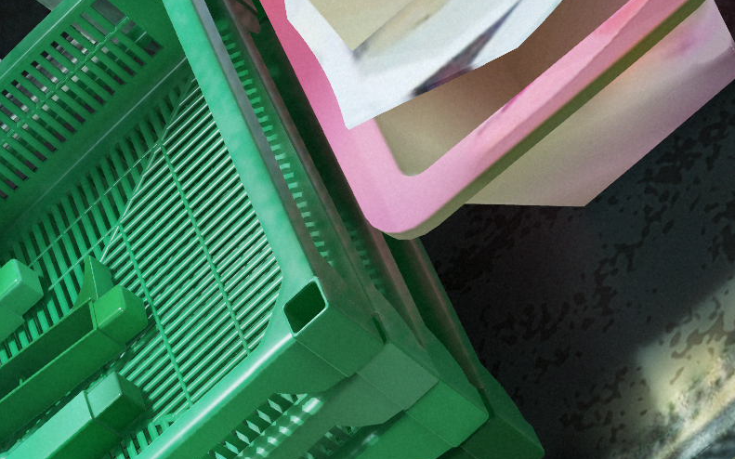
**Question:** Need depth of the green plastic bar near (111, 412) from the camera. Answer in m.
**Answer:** 1.95 m

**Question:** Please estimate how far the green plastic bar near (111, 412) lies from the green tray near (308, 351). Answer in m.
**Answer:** 0.15 m

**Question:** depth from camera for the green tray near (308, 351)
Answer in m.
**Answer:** 1.82 m

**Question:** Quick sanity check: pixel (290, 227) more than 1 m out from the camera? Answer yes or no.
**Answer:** Yes

